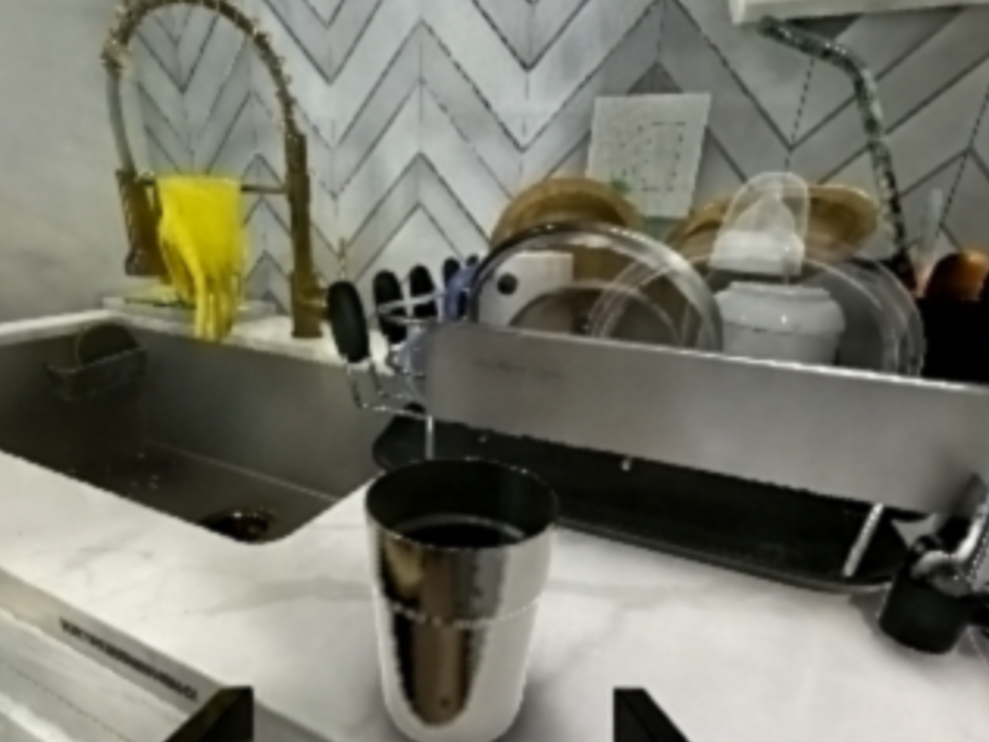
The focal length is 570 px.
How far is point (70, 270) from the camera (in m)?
0.93
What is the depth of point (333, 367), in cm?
79.0
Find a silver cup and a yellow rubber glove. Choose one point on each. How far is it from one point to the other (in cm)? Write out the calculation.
Silver cup: pixel (436, 571), depth ≈ 17.5 cm
Yellow rubber glove: pixel (192, 217), depth ≈ 68.7 cm
Gap across the image ≈ 45.2 cm
Depth gap = 68.7 - 17.5 = 51.2 cm
Straight-line distance = √(gap across the image² + depth gap²) = √(45.2² + 51.2²) = 68.3 cm
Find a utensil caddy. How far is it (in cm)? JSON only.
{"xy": [965, 342], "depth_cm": 25.1}
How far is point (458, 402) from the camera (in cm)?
34.9
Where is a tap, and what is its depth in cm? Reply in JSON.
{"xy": [308, 286], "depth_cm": 81.5}
